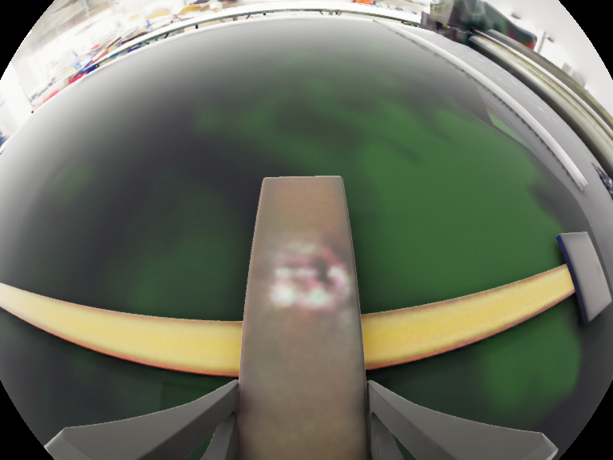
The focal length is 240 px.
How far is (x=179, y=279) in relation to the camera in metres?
0.145

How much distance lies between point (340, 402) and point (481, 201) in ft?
0.697

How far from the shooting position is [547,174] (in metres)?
0.218

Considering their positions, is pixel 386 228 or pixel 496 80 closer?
pixel 386 228

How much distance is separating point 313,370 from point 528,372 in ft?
0.581

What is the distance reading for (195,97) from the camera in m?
0.291

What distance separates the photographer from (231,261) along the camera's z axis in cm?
15.3

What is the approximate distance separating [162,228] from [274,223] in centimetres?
10.9

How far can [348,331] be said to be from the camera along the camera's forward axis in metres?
0.091

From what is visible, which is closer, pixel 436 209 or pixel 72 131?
pixel 436 209

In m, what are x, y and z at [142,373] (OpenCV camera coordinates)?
(-0.108, 0.094, 0.108)

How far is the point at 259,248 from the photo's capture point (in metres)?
0.115

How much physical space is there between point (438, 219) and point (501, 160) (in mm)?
174

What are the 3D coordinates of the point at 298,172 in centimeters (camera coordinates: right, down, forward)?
(-0.7, -4.9, 19.6)

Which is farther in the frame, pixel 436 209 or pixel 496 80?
pixel 496 80

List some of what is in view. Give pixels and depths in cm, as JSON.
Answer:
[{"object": "long white rod", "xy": [559, 153], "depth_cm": 25.2}, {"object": "long yellow strip", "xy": [187, 340], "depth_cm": 11.6}, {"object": "grey square block", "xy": [571, 250], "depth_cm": 13.1}, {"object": "long brown block", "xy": [326, 405], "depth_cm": 7.2}]

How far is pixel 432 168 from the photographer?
203 mm

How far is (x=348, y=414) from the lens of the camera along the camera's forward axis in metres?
0.070
